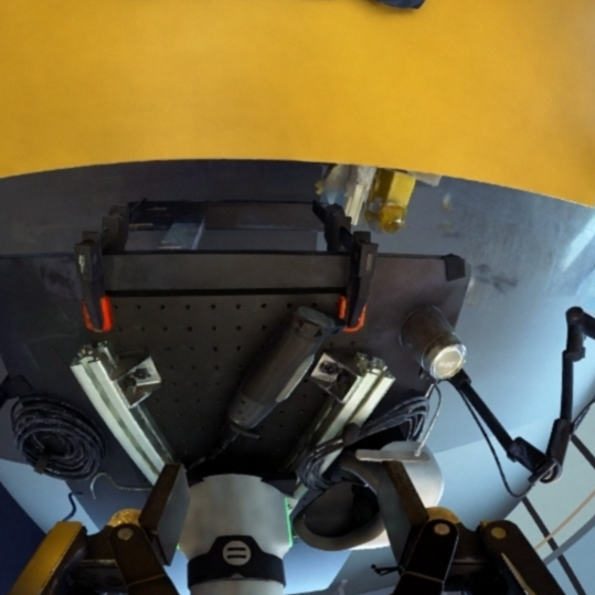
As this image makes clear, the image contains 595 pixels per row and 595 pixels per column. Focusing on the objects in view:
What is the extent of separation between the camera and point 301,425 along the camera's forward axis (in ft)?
1.416

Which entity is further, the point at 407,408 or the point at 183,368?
the point at 407,408

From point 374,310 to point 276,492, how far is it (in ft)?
0.894

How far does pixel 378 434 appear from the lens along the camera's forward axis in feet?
1.427

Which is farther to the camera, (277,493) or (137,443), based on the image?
(277,493)

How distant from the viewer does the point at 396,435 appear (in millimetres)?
445

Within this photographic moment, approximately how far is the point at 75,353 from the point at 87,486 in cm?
30.7

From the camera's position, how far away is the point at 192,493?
37.6cm

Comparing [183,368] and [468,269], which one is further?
[468,269]

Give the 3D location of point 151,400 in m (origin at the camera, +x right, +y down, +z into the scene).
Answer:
(-0.174, 0.125, 0.373)

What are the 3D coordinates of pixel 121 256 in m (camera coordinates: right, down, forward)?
(-0.173, -0.040, 0.304)

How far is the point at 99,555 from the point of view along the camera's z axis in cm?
6.6

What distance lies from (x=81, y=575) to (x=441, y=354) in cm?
35.1

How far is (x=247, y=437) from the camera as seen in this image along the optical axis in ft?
1.396

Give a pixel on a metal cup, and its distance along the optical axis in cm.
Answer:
(414, 332), 37.3 cm

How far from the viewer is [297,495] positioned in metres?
0.444

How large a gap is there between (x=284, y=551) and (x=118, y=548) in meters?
0.377

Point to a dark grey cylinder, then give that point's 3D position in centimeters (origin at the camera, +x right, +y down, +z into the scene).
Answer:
(252,394), at (-4.7, 10.3, 34.7)

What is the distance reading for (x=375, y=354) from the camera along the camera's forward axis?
414 millimetres
